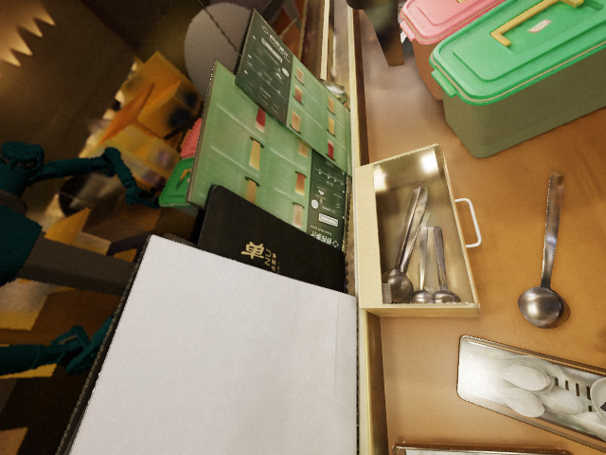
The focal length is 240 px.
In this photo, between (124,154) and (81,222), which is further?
(124,154)

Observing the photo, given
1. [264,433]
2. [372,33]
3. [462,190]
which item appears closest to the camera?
[264,433]

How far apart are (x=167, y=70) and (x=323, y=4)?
1.269m

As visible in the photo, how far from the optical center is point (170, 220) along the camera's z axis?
1.079 feet

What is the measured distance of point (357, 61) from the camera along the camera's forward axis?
96.0cm

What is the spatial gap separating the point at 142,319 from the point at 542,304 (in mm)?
636

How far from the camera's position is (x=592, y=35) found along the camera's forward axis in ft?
1.327

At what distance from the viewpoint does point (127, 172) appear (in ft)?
0.959

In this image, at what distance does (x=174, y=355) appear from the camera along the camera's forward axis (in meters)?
0.280

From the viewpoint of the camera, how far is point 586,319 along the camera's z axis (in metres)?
0.422

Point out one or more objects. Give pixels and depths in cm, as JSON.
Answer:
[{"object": "ladle box", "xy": [402, 220], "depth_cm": 52.7}, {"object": "metal utensil", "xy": [537, 299], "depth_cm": 44.6}, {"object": "green drink menu", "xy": [261, 57], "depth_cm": 58.0}]

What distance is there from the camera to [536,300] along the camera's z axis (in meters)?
0.446

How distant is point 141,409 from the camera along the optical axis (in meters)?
0.246

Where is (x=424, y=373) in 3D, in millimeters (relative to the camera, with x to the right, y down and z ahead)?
(256, 306, 508)

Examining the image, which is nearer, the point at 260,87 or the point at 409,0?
the point at 260,87

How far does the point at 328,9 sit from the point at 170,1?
112.8cm

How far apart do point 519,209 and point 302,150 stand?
51.5 cm

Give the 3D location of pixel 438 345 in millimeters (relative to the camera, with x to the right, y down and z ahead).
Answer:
(289, 251, 514)
